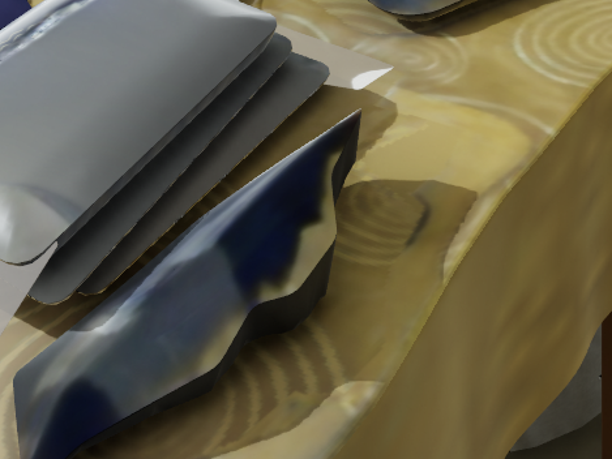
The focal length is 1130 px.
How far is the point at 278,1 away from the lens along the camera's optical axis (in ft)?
2.728

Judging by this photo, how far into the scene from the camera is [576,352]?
79.5 centimetres

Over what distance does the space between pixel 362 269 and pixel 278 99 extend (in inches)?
6.17

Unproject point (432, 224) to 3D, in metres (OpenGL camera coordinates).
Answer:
(0.067, 0.003, -0.612)

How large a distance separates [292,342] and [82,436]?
115mm

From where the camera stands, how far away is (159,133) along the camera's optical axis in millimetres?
631

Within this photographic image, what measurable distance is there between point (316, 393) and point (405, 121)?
0.219 metres

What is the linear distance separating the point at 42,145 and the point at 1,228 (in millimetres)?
65

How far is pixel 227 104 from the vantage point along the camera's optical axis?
0.685 m

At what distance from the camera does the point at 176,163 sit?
0.647 metres

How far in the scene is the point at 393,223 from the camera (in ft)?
2.033

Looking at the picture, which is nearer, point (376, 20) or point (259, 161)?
point (259, 161)

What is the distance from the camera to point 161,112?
640mm

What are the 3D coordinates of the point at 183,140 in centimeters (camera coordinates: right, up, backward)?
(-7.2, 5.3, -66.2)

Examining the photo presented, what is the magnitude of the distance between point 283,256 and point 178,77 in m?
0.165

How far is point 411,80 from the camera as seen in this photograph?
723 millimetres

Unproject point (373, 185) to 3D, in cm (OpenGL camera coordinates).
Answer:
(3.8, 2.5, -64.7)

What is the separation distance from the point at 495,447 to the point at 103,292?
279mm

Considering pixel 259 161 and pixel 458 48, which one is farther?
pixel 458 48

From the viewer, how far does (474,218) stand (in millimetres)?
606
